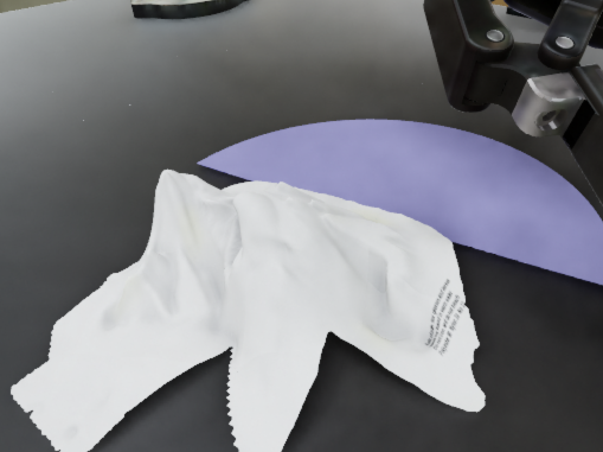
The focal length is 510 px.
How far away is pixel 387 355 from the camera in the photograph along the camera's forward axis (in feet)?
0.663

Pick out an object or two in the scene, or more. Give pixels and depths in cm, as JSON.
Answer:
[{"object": "crumpled white sheet", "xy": [277, 249], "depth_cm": 20.5}, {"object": "lilac half round sheet", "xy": [444, 170], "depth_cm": 31.9}]

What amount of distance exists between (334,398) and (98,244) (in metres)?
0.168

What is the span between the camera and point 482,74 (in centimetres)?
14.6

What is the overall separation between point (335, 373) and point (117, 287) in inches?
4.32

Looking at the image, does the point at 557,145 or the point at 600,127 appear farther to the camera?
the point at 557,145

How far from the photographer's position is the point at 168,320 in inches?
9.02

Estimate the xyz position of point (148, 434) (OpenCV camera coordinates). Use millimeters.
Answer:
(-56, 76, 196)

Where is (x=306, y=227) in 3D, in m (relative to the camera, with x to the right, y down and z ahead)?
(0.002, 0.000, 0.208)

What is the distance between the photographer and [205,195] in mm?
237

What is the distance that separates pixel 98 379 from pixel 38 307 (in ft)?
0.222

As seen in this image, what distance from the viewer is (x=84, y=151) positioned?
0.395 metres

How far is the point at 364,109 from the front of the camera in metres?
0.411

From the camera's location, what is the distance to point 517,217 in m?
0.273

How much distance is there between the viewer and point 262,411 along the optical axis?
0.627 ft

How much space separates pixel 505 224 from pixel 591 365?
0.290 feet

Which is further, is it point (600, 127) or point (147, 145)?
point (147, 145)
